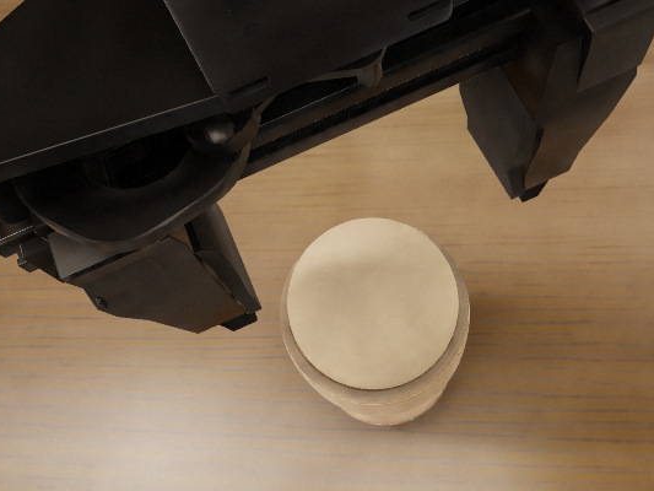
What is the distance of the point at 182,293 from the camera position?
4.37 inches

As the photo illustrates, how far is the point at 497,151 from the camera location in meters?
0.127

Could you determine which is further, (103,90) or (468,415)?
(468,415)

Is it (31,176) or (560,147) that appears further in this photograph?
(560,147)

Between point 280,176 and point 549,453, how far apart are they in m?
0.128

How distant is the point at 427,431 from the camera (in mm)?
218

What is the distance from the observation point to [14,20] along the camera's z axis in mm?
86

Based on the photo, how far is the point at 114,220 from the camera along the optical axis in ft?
0.275

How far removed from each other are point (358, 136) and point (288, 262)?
5.3cm

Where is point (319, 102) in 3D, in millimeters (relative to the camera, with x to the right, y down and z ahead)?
(-1, -19, 96)

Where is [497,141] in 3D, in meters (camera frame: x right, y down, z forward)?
(0.029, -0.018, 0.124)

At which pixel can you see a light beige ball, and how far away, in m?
(403, 291), 0.155 m

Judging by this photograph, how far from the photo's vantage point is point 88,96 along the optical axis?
0.080m

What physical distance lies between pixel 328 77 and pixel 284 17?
1.5 cm

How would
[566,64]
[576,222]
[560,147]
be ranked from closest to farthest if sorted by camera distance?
[566,64] < [560,147] < [576,222]

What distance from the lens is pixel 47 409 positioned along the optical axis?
0.237m

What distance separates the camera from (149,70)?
3.15 inches
